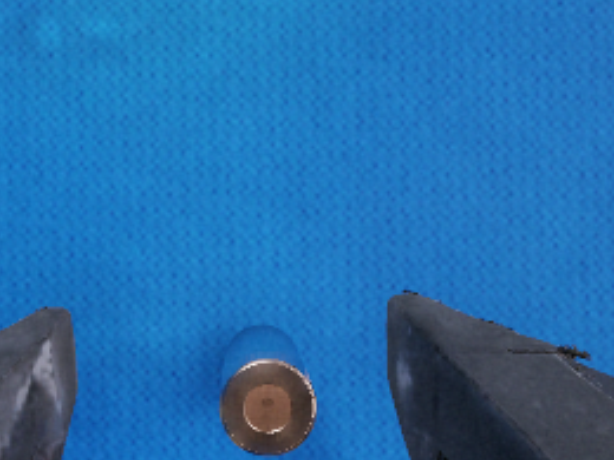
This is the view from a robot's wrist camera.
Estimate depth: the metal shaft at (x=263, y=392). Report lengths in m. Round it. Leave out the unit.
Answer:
0.17
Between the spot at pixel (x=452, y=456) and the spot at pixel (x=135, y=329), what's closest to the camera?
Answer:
spot at pixel (x=452, y=456)
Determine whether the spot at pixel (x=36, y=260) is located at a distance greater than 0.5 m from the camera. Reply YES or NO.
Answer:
NO
